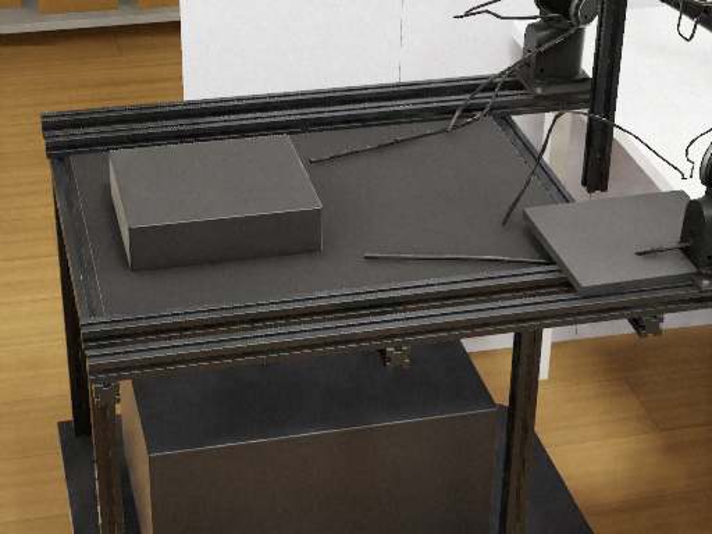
Guess how far the box at (162, 203) is from the lens.
[A] 3.99 m
[B] 13.40 m
[C] 2.18 m
[D] 7.31 m
C
Guess how far point (573, 383) is from the lens.
[A] 1.48 m
[B] 3.31 m
[C] 2.21 m
B
Guess how far point (601, 22) is from the lens.
[A] 8.62 m
[B] 4.43 m
[C] 1.17 m
[D] 2.27 m
D
Guess how far point (341, 191) is from the lens.
[A] 2.37 m
[B] 1.29 m
[C] 0.70 m
[D] 0.38 m
A
